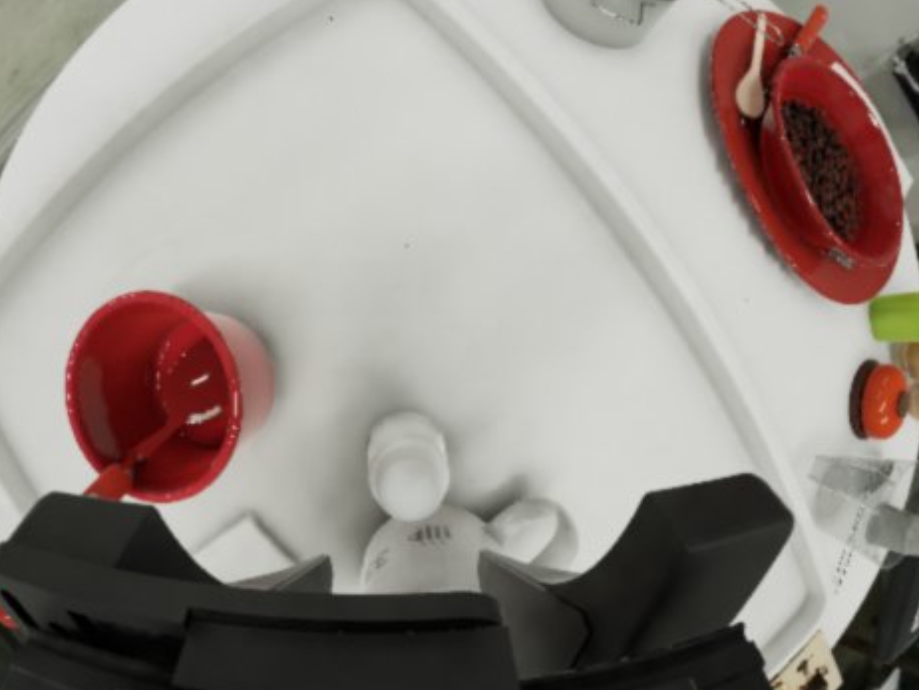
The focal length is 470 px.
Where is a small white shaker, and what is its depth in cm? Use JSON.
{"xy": [414, 456], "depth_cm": 19.0}
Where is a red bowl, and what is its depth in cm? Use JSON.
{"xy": [884, 211], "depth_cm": 21.8}
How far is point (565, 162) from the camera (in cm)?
25.0
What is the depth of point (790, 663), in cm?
22.8
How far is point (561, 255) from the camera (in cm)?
25.7
